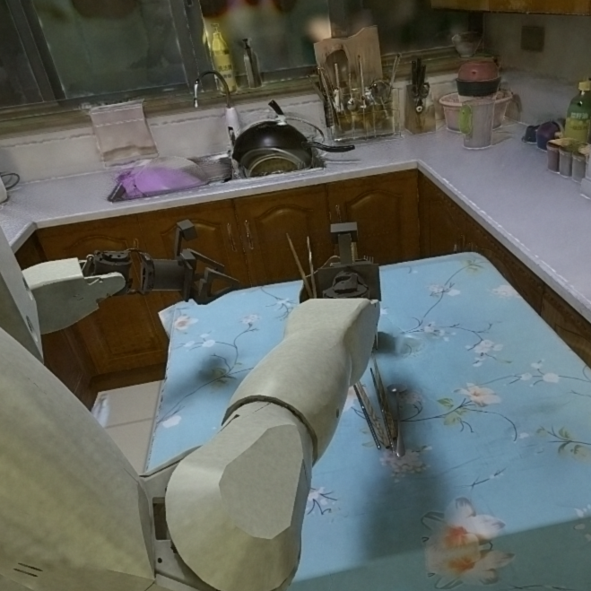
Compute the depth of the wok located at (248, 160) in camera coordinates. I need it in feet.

6.7

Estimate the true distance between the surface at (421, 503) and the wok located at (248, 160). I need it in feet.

5.2

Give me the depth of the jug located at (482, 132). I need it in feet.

6.4

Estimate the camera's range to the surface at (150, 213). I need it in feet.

6.6

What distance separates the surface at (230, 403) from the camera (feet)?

1.6

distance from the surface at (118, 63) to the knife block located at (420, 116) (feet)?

4.5

